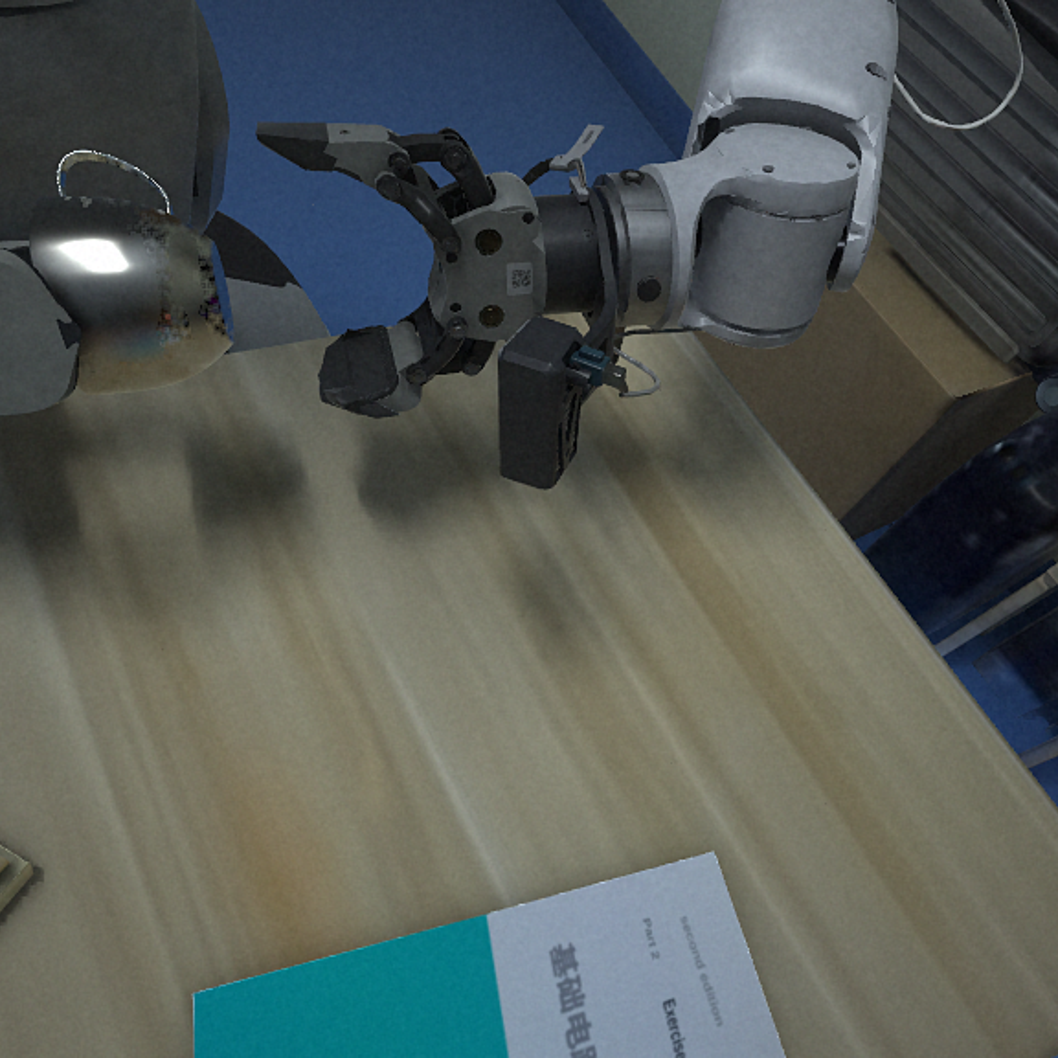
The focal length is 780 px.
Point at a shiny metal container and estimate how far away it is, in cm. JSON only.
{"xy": [120, 294], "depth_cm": 30.5}
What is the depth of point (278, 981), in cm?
34.3
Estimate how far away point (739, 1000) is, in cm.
40.1
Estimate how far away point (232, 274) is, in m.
1.04
